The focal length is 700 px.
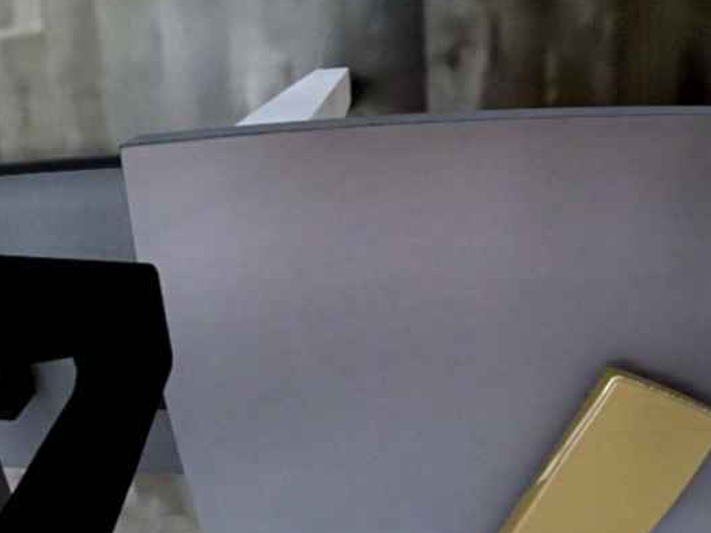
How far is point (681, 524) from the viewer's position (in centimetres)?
36.3

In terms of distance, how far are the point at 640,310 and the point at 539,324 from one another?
0.052 m

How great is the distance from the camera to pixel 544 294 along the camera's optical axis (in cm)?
31.4

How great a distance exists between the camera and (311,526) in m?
0.361

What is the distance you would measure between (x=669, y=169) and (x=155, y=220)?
23.4cm

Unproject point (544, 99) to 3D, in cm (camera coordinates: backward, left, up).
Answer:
(-102.0, -28.6, 25.7)

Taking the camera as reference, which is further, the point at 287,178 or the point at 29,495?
the point at 287,178

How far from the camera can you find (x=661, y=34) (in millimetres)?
976

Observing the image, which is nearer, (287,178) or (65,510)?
(65,510)

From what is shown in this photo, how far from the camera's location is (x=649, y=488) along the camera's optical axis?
331mm

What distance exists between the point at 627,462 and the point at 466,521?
0.093 metres

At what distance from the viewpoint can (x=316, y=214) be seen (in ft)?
0.996

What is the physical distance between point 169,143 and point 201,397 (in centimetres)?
12.3

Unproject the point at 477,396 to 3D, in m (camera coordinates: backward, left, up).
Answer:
(-0.333, -0.059, -0.064)

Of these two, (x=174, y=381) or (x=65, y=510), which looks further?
(x=174, y=381)

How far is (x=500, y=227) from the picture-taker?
0.304 m

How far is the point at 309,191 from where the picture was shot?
0.300m

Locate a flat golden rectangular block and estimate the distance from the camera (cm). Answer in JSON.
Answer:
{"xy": [567, 439], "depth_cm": 32.7}
